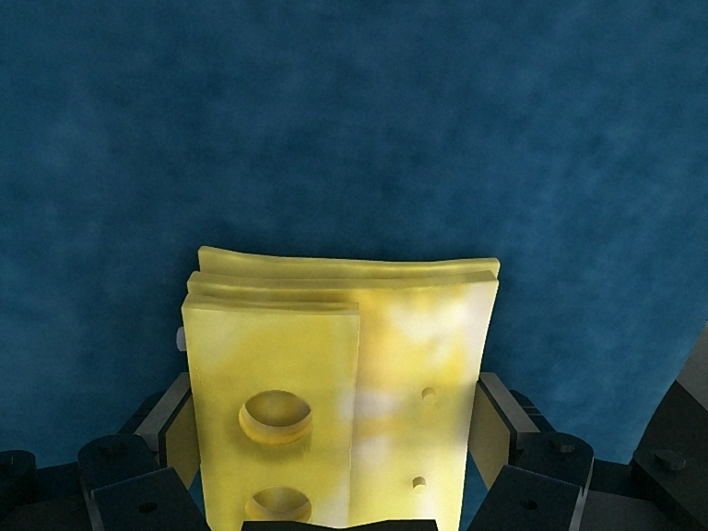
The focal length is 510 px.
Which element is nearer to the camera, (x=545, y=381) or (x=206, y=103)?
(x=206, y=103)

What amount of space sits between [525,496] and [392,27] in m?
0.099

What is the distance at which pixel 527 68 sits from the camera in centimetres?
12.0

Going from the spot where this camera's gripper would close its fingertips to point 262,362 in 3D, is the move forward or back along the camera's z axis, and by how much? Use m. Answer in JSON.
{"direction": "back", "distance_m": 0.024}

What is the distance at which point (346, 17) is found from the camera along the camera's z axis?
4.53 inches

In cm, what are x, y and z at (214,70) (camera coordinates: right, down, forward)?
(-3.3, -4.6, 11.9)

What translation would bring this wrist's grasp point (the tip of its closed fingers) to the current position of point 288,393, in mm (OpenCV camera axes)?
(-13, -5, -11)

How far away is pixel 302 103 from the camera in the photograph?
0.400ft

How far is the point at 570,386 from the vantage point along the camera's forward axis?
15.4 cm

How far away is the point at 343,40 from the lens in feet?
0.383

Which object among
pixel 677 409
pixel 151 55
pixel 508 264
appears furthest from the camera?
pixel 677 409

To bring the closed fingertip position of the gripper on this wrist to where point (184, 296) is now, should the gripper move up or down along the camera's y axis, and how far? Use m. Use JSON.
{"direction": "up", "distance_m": 0.031}

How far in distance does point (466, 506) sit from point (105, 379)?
123 millimetres

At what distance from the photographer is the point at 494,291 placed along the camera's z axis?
0.126 m

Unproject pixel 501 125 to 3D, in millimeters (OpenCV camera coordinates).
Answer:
(36, -34, 125)

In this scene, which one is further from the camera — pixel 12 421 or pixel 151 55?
pixel 12 421

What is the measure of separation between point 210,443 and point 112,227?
0.204ft

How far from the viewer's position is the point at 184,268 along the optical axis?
0.451 feet

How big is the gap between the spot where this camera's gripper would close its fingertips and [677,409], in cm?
17.7

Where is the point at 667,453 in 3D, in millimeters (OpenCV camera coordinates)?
(60, 36, 97)

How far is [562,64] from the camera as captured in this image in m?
0.119

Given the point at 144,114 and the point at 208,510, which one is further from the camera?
the point at 208,510

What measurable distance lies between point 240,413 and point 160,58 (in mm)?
89

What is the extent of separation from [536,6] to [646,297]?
0.275ft

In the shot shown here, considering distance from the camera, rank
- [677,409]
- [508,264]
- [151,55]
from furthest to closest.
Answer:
[677,409], [508,264], [151,55]

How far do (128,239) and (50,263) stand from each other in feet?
0.075

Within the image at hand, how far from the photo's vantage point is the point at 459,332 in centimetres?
13.0
